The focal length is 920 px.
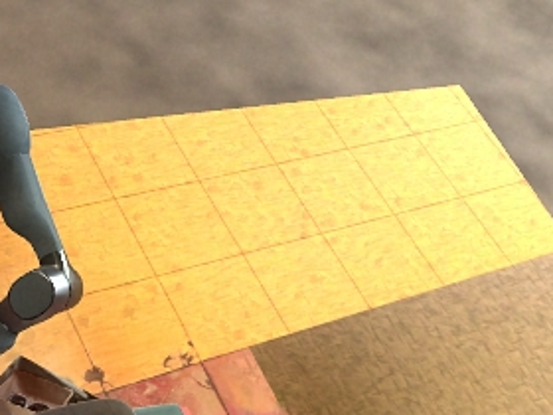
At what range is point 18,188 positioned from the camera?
166.0cm

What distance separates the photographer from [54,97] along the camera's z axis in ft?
9.232

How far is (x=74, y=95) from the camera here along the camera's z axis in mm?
2847

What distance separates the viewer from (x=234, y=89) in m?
3.106

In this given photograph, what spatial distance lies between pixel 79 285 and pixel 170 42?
5.311 ft

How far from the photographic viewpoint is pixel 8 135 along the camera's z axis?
65.20 inches

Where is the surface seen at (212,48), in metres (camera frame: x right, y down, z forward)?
(-0.226, -0.539, 3.203)

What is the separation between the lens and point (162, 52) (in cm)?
310.8

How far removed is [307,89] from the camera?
3.226 meters

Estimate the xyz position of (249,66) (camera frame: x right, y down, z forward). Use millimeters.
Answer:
(-99, -476, 3208)

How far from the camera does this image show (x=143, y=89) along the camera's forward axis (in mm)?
2964

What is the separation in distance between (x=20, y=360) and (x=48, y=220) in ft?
1.842

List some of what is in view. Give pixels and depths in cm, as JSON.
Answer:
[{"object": "small open container", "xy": [44, 390], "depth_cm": 209.6}]

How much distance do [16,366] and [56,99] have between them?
100.6 cm

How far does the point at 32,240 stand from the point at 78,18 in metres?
1.577
